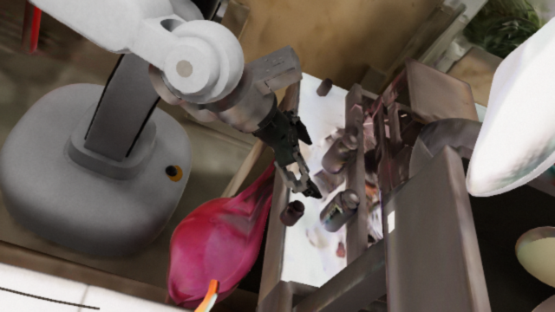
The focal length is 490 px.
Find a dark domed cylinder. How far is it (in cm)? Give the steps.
Position in the image: (334, 219)
Endpoints: (322, 227), (357, 192)
Span in the image = sqrt((357 - 322)**2 + (227 - 192)**2) = 49 px
True span ~ 9.4 cm
Distance from the camera = focal length * true span / span in the image = 490 * 9.4 / 49 = 94.0 cm
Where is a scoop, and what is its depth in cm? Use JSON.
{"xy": [212, 288], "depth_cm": 72.2}
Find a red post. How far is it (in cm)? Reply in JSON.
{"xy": [29, 27], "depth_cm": 191.7}
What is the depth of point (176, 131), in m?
1.718
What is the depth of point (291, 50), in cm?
58.8
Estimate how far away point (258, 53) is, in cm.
188.3
